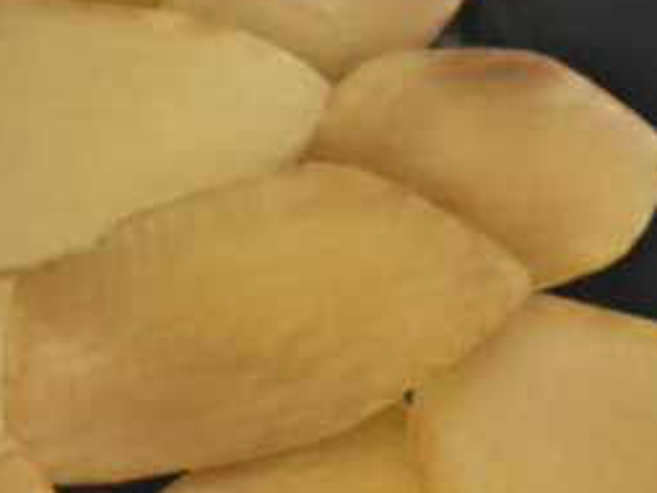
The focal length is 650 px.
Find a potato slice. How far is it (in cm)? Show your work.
Location: (144, 364)
Endpoints: (0, 379), (505, 253)
Apparent span = √((505 - 0)² + (379 - 253)²) = 520 px
Real span ≈ 5.9 cm
Distance = focal length × real span / apparent span = 650 × 5.9 / 520 = 7.4 cm
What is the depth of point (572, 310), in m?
0.08
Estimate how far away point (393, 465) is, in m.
0.08
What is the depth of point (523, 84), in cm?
8.2
